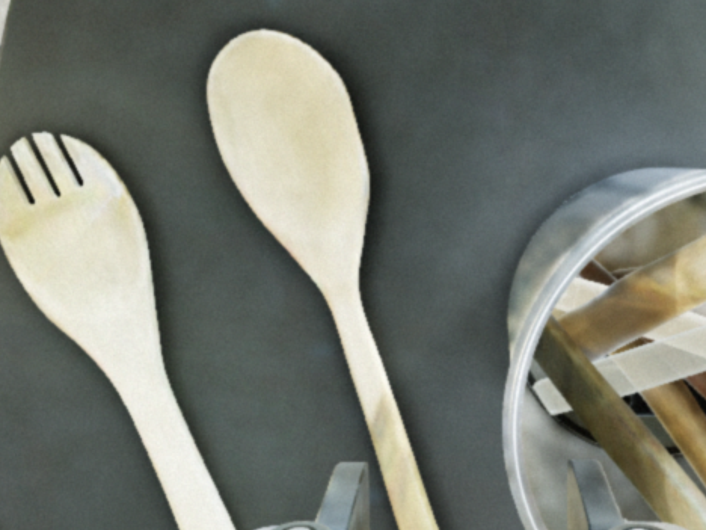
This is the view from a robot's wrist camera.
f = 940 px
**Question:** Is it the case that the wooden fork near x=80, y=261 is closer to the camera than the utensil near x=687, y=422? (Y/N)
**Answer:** N

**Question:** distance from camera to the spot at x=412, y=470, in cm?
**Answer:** 41.1 cm

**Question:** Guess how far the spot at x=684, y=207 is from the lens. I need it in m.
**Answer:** 0.388 m

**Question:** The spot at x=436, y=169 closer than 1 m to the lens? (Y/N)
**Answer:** Y

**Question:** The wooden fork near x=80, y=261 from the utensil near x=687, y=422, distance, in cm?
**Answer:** 26.0 cm

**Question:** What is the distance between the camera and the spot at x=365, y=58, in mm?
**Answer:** 399 mm

